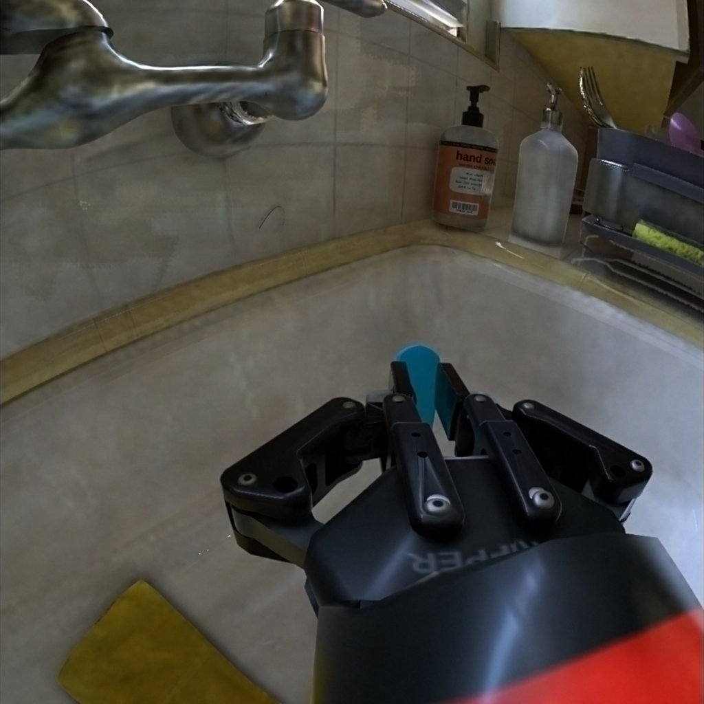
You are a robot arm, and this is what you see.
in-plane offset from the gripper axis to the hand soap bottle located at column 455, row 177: 82 mm to the right; 135 mm up
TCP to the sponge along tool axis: 71 mm
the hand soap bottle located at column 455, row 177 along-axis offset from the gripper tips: 254 mm
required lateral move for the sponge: Right
